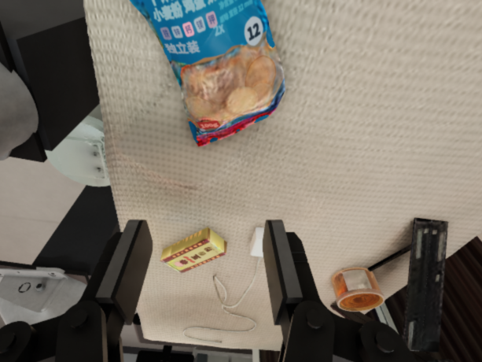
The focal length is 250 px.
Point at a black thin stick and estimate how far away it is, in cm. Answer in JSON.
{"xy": [408, 247], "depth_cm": 45.3}
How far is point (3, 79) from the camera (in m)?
0.262
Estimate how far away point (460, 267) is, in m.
0.685
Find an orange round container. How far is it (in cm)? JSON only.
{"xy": [352, 275], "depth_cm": 50.1}
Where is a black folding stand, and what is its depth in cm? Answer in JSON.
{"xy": [421, 341], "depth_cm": 39.8}
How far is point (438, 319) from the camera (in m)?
0.400
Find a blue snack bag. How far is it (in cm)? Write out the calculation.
Position in the image: (221, 52)
Edge pixels: (173, 71), (269, 26)
Apparent size = √((269 - 173)² + (71 - 26)²) = 106 px
Real size ≈ 9.8 cm
Distance from the camera = focal length · real size / apparent size = 250 · 9.8 / 106 = 23.1 cm
